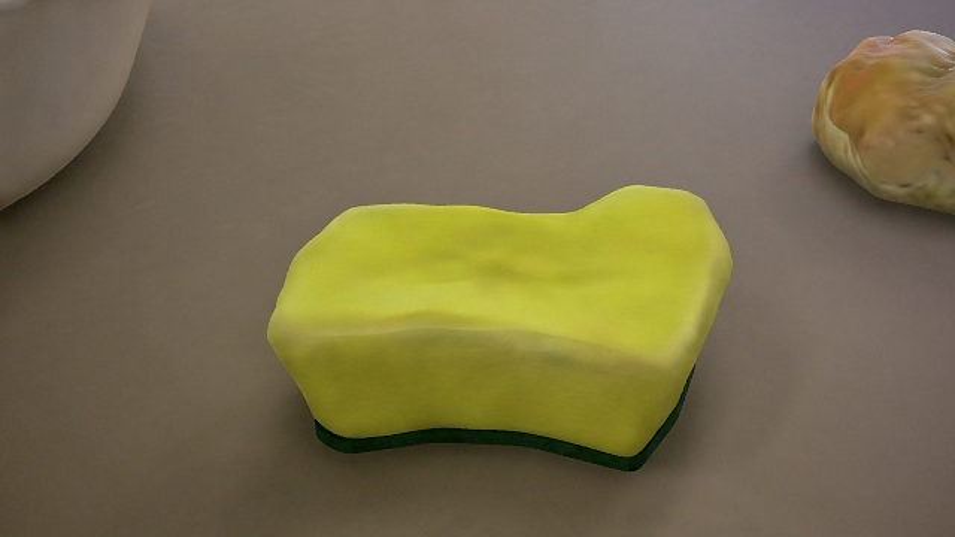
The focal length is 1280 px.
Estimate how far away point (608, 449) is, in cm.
21.6
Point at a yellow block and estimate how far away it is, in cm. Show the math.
Pixel: (414, 300)
Opposite edges: (276, 305), (707, 332)
Apparent span = sqrt((707 - 276)^2 + (332 - 305)^2) = 432 px
Actual span: about 7.2 cm
Distance from the camera = focal length * actual span / apparent span = 1280 * 7.2 / 432 = 21.3 cm
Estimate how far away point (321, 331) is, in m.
0.210
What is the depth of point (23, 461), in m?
0.224
